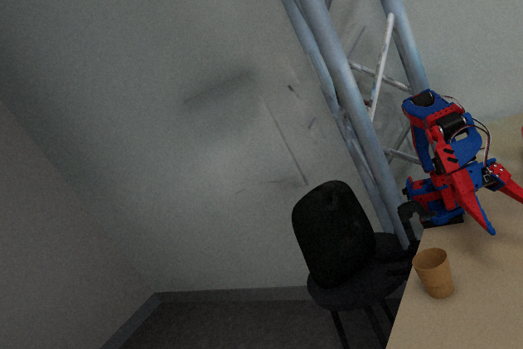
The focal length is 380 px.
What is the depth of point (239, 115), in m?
1.536
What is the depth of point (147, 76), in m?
1.619
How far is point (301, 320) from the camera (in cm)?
192.0
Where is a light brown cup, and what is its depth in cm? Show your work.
Pixel: (428, 272)
Endpoints: (425, 249), (448, 296)
Apparent size = sqrt((448 - 425)^2 + (296 - 249)^2) = 52 px
Actual size ≈ 8.0 cm
Distance = focal length * actual size / apparent size = 380 * 8.0 / 52 = 58.5 cm
